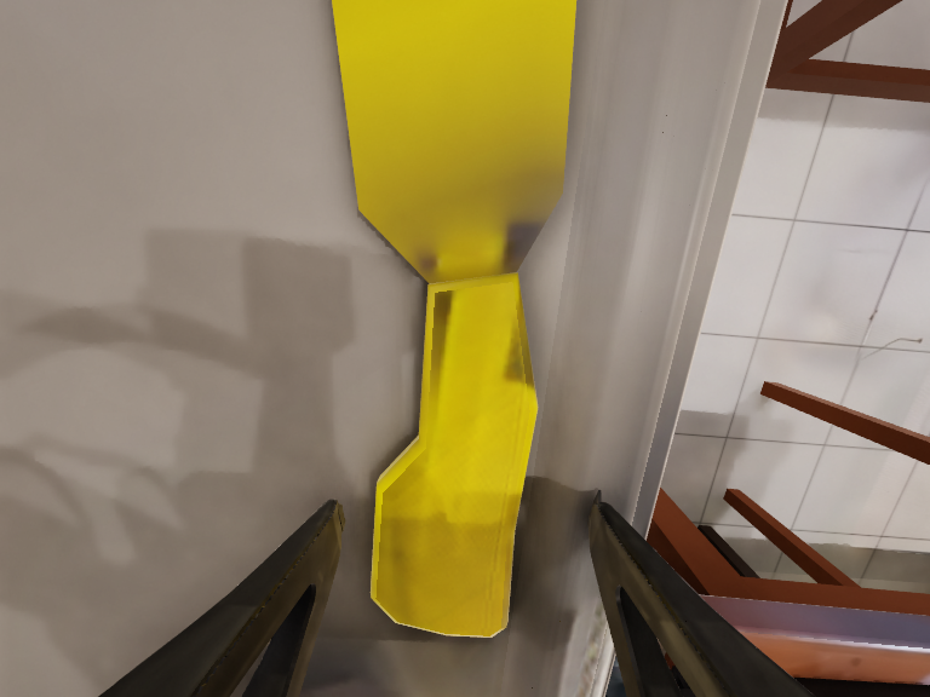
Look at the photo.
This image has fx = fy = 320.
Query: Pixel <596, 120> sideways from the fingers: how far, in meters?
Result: Right: 0.032 meters.
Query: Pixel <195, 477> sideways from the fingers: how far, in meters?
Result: Left: 0.092 meters.
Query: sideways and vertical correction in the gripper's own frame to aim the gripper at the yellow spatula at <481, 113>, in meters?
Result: Right: 0.003 meters; up: 0.105 meters.
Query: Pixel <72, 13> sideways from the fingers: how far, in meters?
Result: Left: 0.096 meters.
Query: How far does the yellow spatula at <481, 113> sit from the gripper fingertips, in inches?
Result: 4.3 inches.
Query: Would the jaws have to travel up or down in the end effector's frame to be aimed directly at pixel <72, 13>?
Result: Up.
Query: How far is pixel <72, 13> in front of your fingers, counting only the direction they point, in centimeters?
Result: 3.9 centimeters.
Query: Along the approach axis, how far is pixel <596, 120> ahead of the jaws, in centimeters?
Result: 3.7 centimeters.
